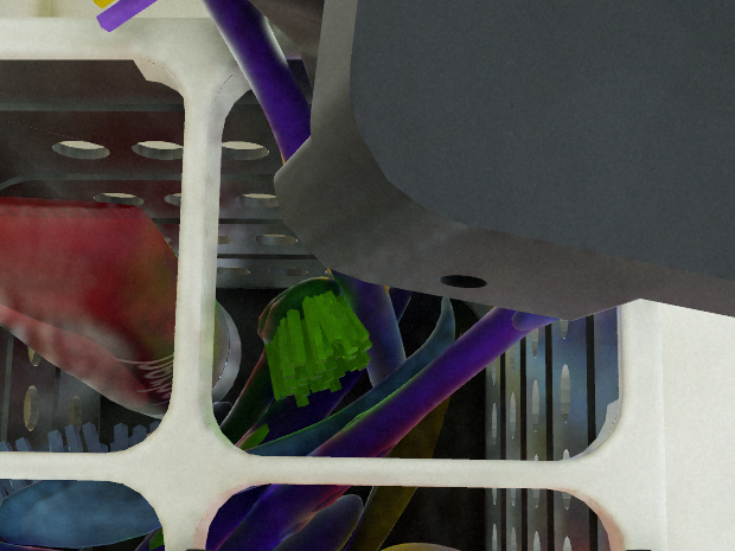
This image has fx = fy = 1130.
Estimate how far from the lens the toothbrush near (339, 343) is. About 18.4 centimeters.
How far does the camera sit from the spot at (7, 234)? About 14.0 centimeters.
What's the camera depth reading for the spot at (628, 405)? About 13.6 centimeters.
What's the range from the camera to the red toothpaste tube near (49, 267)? About 15.2 centimeters.
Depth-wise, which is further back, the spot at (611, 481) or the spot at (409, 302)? The spot at (409, 302).
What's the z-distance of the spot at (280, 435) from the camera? About 21.7 centimeters.
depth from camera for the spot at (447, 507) About 26.0 centimeters.
